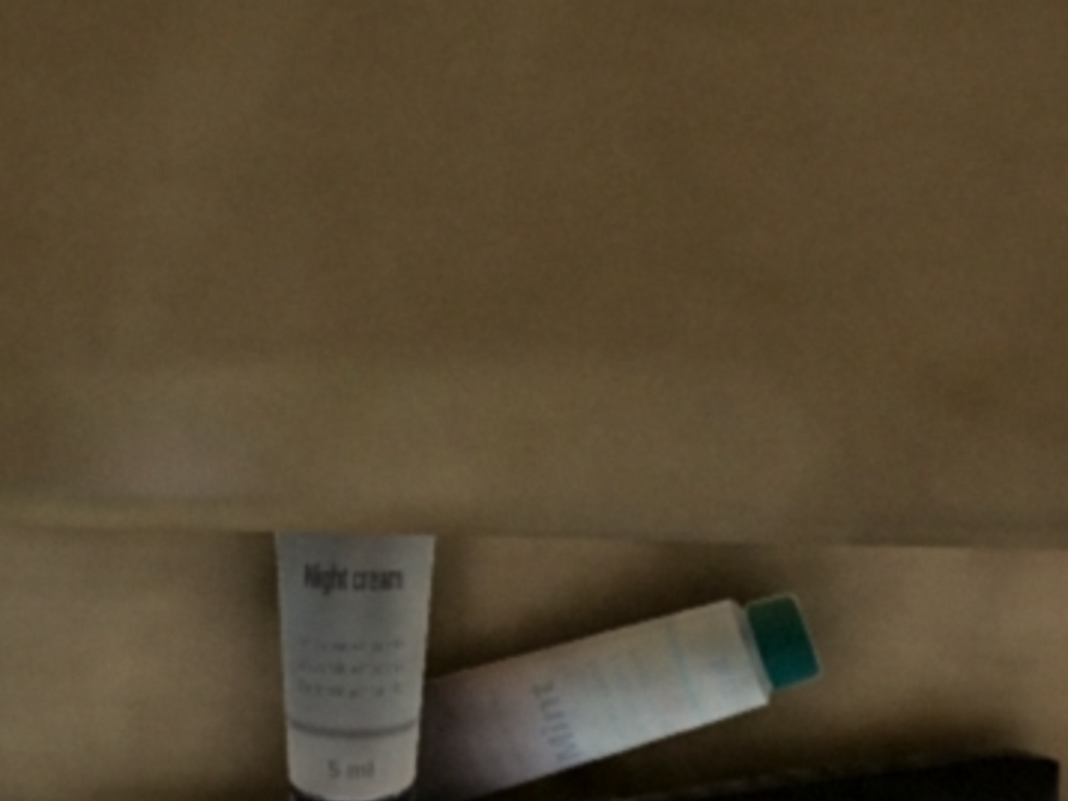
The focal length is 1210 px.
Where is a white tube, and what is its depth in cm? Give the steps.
Pixel: (662, 667)
Edges: (558, 646), (595, 758)
Size in pixels = sqrt((595 - 558)^2 + (758 - 646)^2) = 118 px
Actual size ≈ 1.7 cm
Depth = focal length * actual size / size in pixels = 1210 * 1.7 / 118 = 17.4 cm
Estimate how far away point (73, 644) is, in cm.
18.2
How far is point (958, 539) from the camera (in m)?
0.086
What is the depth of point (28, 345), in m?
0.081
